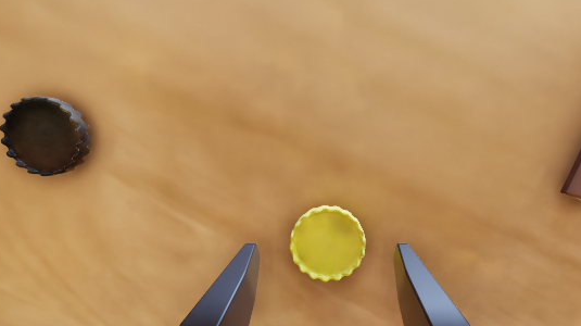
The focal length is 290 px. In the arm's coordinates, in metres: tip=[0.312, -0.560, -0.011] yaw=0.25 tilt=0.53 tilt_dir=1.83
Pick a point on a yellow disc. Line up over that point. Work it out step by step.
Yellow disc: pixel (320, 235)
Spot straight below the gripper: (327, 239)
Error right in the image ≈ -0.003 m
Error up in the image ≈ 0.002 m
Image right, in the arm's axes = (cos(yaw), sin(yaw)) = (cos(0.25), sin(0.25)) = (0.969, 0.247)
Image up, in the arm's axes = (-sin(yaw), cos(yaw)) = (-0.247, 0.969)
Move = error right × image right + error up × image up = -0.003 × (0.969, 0.247) + 0.002 × (-0.247, 0.969) = (-0.003, 0.001) m
Target = tip + move = (0.312, -0.560) + (-0.003, 0.001) = (0.309, -0.559) m
Length of the move = √((-0.003)² + 0.001²) = 0.003 m
Lined up before moving (within 0.02 m)? 0.003 < 0.02, so yes
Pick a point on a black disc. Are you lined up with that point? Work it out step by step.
Black disc: pixel (42, 123)
Spot straight below the gripper: (327, 239)
Error right in the image ≈ -0.116 m
Error up in the image ≈ 0.048 m
Image right, in the arm's axes = (cos(yaw), sin(yaw)) = (cos(0.25), sin(0.25)) = (0.969, 0.247)
Image up, in the arm's axes = (-sin(yaw), cos(yaw)) = (-0.247, 0.969)
Move = error right × image right + error up × image up = -0.116 × (0.969, 0.247) + 0.048 × (-0.247, 0.969) = (-0.124, 0.018) m
Target = tip + move = (0.312, -0.560) + (-0.124, 0.018) = (0.188, -0.542) m
Length of the move = √((-0.124)² + 0.018²) = 0.125 m
Lined up (within 0.02 m)? 0.125 ≥ 0.02, so no
